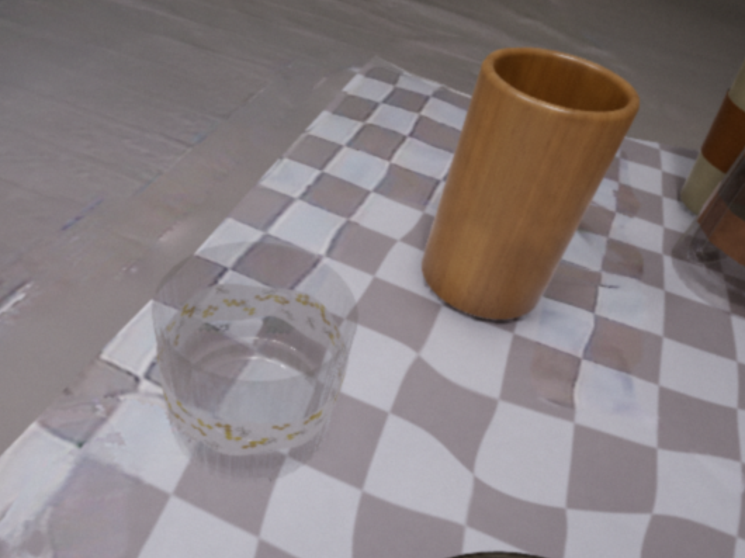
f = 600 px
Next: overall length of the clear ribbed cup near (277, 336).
95 millimeters
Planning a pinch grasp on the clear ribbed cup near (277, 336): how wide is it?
68 millimeters
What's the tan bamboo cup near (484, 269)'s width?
69 millimeters
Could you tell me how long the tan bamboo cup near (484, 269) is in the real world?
136 millimeters
